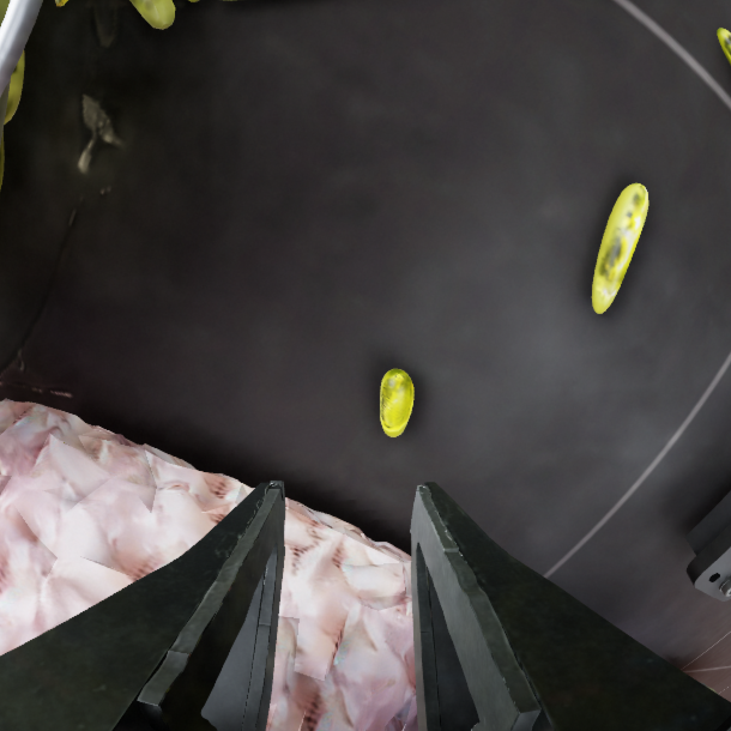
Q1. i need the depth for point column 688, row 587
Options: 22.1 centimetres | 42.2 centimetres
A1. 22.1 centimetres

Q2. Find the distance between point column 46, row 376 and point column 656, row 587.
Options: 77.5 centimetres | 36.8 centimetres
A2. 36.8 centimetres

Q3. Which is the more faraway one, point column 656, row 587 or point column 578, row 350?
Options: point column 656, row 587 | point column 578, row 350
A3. point column 656, row 587

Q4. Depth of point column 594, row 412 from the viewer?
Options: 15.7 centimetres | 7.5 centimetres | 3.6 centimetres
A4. 15.7 centimetres

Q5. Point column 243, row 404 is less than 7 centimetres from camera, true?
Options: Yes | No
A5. No

